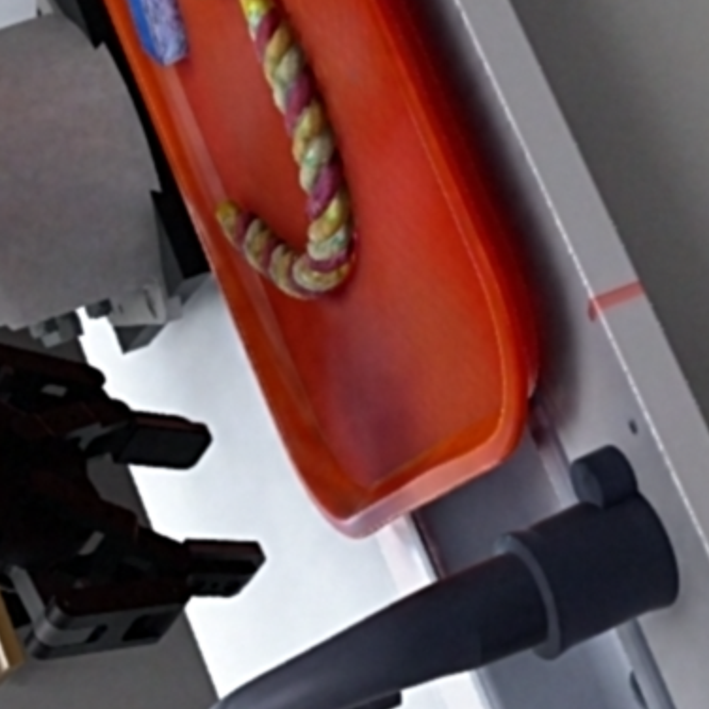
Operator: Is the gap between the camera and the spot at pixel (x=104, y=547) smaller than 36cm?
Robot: No.
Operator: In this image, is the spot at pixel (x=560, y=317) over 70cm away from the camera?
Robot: No.
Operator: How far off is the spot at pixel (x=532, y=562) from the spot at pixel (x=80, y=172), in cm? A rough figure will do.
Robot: I'd say 40cm.
